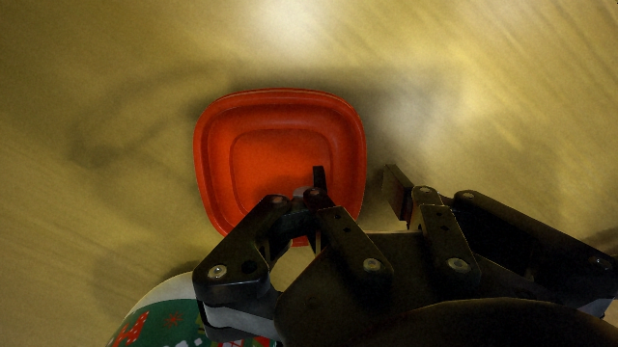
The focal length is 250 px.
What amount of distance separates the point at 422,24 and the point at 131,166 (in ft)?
0.67

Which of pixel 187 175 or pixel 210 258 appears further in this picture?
pixel 187 175

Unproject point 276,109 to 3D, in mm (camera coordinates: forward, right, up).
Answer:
(152, -20, 39)

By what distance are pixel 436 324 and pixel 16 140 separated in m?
0.25

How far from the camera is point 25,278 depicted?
0.680ft

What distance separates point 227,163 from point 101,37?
3.82 inches

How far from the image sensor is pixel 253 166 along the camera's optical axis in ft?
0.55

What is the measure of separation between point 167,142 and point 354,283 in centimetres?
15.0

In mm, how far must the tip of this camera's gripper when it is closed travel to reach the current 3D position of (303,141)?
43

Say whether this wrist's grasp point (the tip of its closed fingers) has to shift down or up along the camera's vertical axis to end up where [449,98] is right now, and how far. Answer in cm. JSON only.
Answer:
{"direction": "up", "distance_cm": 5.0}

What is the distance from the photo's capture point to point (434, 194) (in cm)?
12.1

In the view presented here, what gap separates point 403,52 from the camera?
0.15 metres

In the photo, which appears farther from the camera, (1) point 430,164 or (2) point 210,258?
(1) point 430,164

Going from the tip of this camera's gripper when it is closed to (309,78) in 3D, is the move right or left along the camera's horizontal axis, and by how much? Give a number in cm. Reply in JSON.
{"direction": "left", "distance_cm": 3.0}

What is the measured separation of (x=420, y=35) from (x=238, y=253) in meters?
0.15

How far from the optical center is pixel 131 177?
17.4cm

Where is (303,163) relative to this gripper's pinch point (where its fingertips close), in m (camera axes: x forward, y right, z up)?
(-0.007, -0.034, 0.009)

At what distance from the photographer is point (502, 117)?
16.5cm

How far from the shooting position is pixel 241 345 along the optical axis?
5.80 inches

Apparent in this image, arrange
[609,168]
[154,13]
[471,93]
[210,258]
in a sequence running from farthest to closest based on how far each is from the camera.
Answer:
[609,168] > [471,93] > [154,13] > [210,258]

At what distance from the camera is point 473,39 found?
0.478 ft

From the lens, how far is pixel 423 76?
15.3 cm

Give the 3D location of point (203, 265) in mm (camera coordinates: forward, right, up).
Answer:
(81, -34, -30)

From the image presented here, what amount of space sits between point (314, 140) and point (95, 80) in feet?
0.45

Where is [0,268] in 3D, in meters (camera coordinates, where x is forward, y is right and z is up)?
(0.203, -0.251, -0.077)

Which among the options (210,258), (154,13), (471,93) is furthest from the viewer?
(471,93)

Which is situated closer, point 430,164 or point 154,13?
point 154,13
